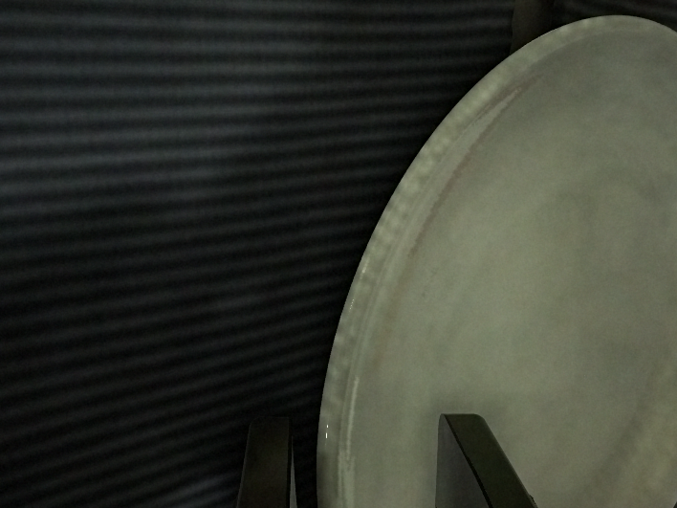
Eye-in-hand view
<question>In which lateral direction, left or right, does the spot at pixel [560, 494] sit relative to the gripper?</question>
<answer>right</answer>
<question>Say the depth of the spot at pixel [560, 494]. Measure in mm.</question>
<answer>156</answer>
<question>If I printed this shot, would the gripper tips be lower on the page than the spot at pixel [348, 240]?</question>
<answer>yes</answer>
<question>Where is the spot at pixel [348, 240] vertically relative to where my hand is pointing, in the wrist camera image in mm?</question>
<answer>37 up</answer>
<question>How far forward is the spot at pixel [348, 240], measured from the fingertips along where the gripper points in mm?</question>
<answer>9</answer>
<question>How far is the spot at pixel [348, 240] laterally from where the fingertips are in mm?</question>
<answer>3 to the left</answer>
